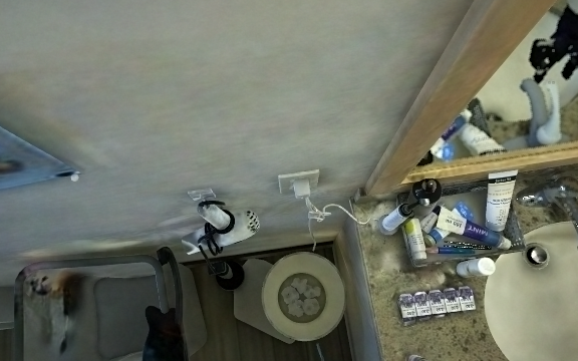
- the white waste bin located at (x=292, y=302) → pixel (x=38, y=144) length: 53 inches
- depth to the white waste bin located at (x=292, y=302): 68 inches
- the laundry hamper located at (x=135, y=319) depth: 59 inches
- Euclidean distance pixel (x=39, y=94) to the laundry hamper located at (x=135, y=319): 49 inches
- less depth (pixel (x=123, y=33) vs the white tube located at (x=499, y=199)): pixel (x=123, y=33)
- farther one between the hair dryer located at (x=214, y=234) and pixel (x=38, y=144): the hair dryer located at (x=214, y=234)
